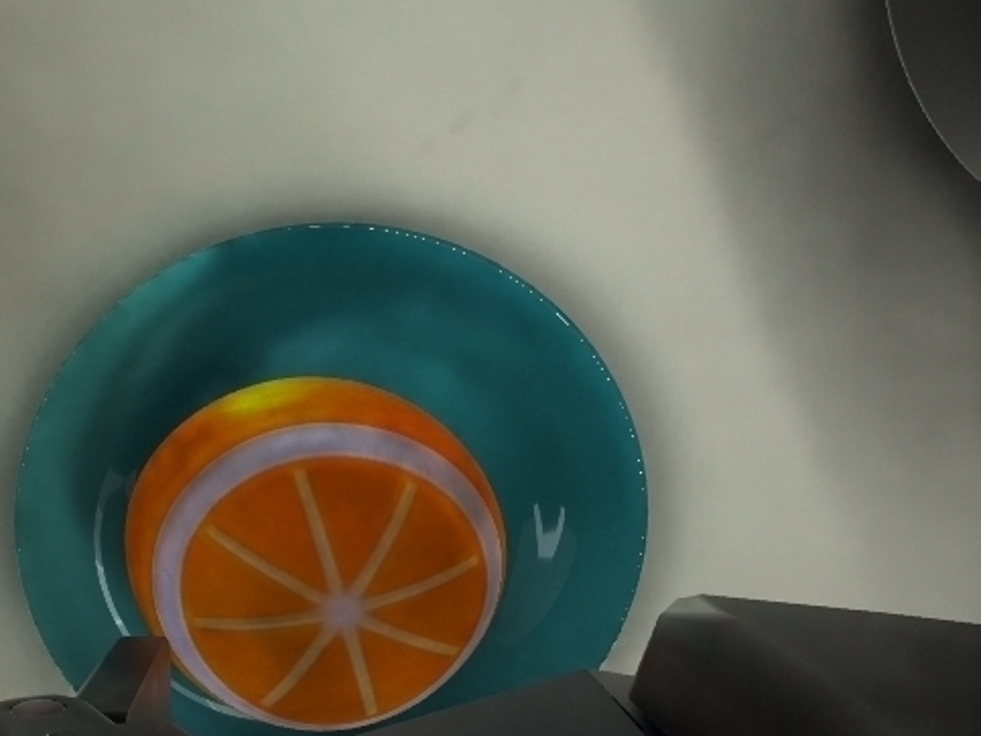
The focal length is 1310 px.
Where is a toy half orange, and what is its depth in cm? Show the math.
Location: (374, 600)
Edges: (186, 421), (445, 680)
Apparent span = sqrt((445 - 186)**2 + (680 - 421)**2) = 366 px
True span ~ 5.4 cm
Distance from the camera = focal length * true span / apparent span = 1310 * 5.4 / 366 = 19.3 cm
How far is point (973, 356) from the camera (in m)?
0.22
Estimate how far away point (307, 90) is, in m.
0.21
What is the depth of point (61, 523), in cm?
22.0
